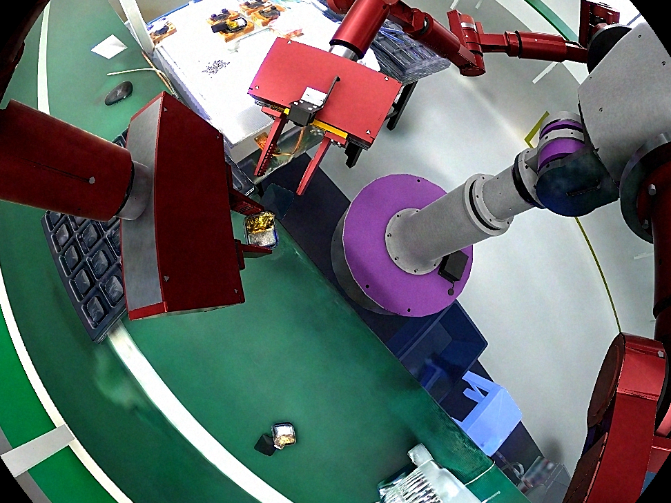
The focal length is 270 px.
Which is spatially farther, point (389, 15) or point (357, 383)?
point (357, 383)

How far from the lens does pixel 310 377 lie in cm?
41.7

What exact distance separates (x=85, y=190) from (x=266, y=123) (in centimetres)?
50.8

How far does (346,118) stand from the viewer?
0.27 meters

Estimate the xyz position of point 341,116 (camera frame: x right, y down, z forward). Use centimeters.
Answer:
(0.7, -14.8, 27.0)

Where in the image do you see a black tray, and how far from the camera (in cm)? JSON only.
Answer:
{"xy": [83, 314], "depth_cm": 33.1}

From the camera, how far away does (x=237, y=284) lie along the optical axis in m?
0.20

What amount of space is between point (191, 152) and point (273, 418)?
1.378 feet

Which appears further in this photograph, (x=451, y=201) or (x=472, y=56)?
(x=451, y=201)

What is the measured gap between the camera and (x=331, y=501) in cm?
36.8

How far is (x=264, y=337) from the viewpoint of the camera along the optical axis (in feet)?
1.37

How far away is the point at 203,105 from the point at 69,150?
1.692ft

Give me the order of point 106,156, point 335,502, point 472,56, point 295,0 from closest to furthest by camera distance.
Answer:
point 106,156 < point 335,502 < point 472,56 < point 295,0

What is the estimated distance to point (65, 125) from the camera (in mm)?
72

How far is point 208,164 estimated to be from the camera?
7.66 inches

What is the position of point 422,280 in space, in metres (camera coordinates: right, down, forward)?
(0.318, 0.106, 0.949)

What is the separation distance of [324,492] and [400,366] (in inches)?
11.83

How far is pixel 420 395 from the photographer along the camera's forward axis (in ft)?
1.45
